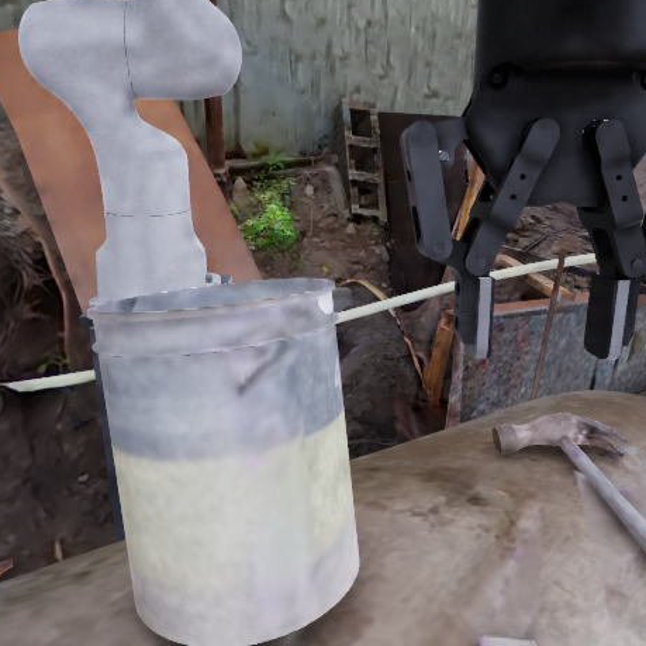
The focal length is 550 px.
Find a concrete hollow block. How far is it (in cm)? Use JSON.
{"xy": [345, 148], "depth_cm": 166.2}
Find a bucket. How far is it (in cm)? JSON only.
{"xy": [259, 484], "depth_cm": 33.4}
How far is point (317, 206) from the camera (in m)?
1.67
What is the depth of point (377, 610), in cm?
39.2
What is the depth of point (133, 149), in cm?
66.5
